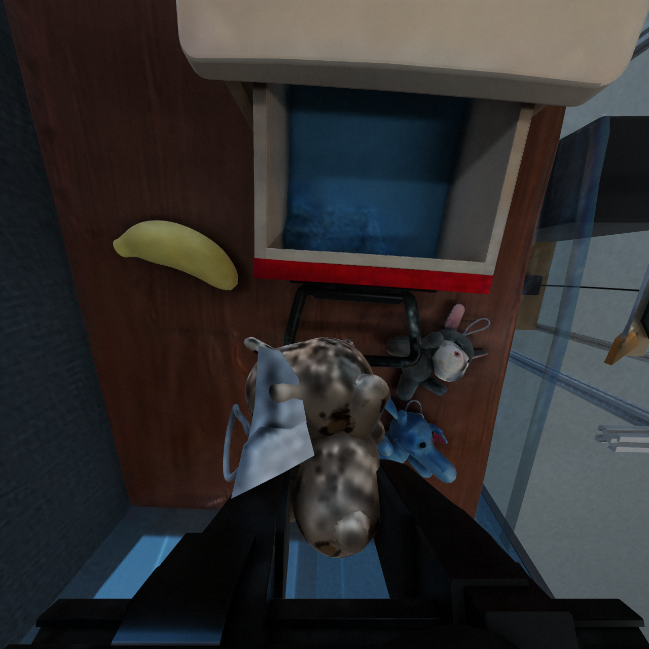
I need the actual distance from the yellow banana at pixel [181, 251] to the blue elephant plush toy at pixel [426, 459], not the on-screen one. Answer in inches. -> Best guess: 9.8 inches.
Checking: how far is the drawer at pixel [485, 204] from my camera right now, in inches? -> Approximately 4.2 inches.
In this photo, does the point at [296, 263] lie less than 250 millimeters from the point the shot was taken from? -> Yes.
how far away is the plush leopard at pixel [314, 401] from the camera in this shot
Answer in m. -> Roughly 0.065 meters from the viewpoint.
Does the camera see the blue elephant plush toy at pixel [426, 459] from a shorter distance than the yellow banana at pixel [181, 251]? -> No.
